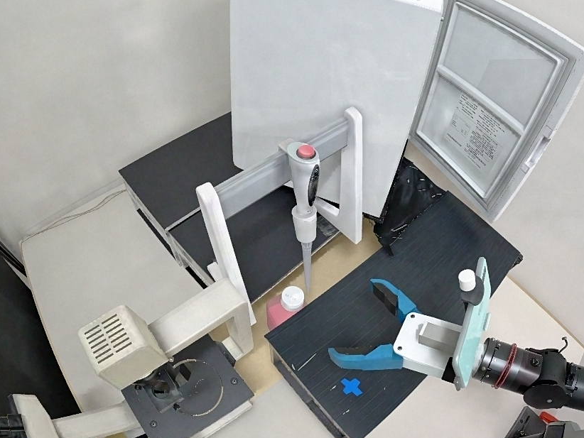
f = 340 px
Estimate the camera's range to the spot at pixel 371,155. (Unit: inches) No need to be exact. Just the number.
23

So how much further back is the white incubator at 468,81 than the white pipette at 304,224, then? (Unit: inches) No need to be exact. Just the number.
4

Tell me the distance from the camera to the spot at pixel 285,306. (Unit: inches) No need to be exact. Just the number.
23

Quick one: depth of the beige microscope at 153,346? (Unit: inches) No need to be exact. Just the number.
12

